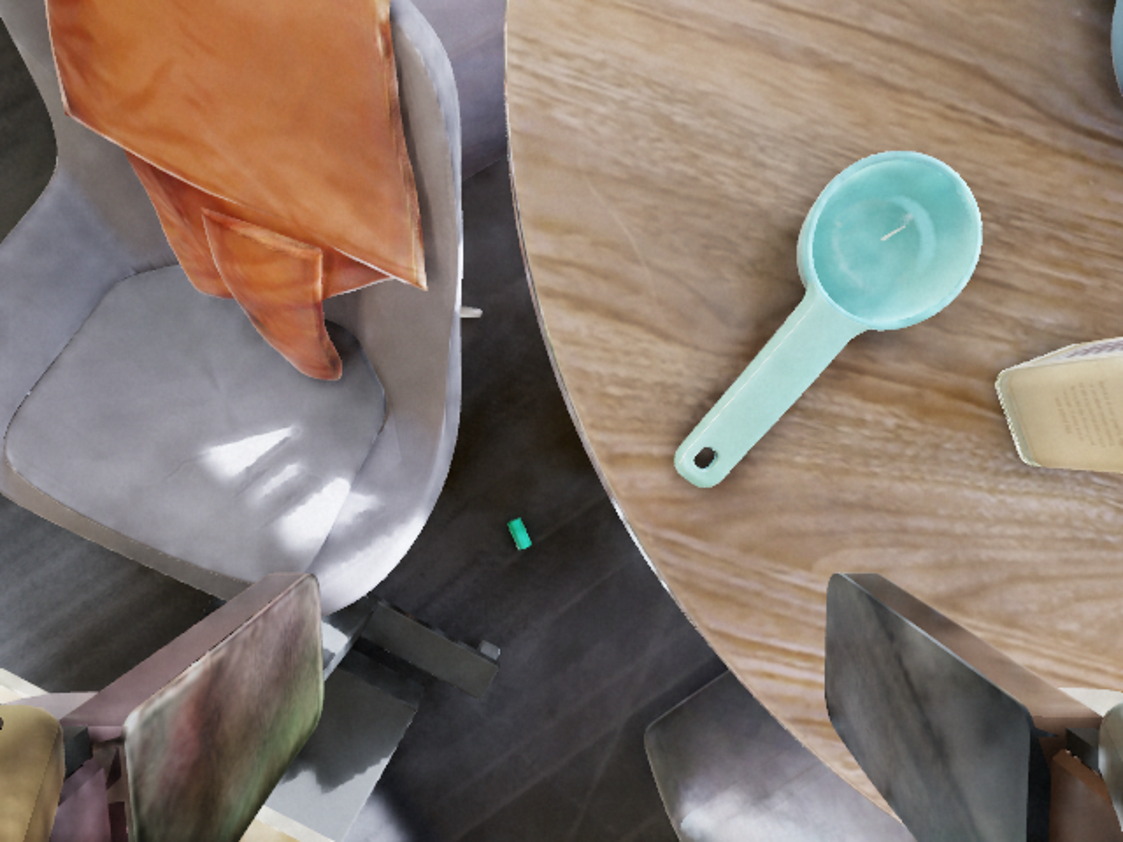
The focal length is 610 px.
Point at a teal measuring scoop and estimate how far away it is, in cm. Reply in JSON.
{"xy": [904, 260], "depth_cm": 24.8}
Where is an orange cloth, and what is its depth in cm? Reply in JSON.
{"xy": [299, 195], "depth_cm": 63.2}
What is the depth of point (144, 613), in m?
1.221
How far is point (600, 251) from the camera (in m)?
0.250
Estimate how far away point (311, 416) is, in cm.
89.8
